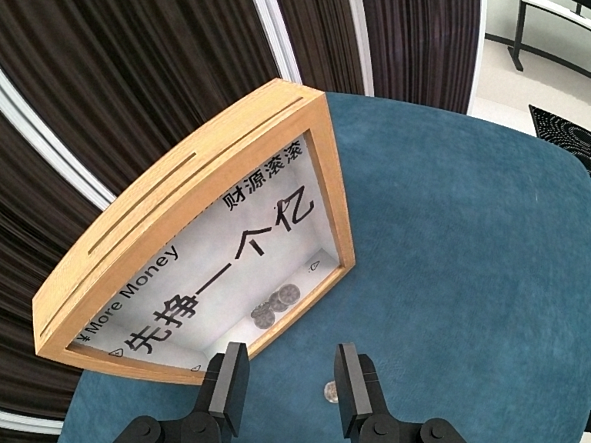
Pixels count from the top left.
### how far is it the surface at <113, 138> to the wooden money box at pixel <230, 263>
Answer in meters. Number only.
0.410

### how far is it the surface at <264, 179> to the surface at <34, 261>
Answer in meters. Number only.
0.456

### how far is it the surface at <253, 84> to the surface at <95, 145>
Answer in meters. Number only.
0.359

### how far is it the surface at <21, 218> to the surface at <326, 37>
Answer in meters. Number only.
0.839

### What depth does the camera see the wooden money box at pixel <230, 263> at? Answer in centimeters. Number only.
16.0

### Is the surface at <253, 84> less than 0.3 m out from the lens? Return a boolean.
False

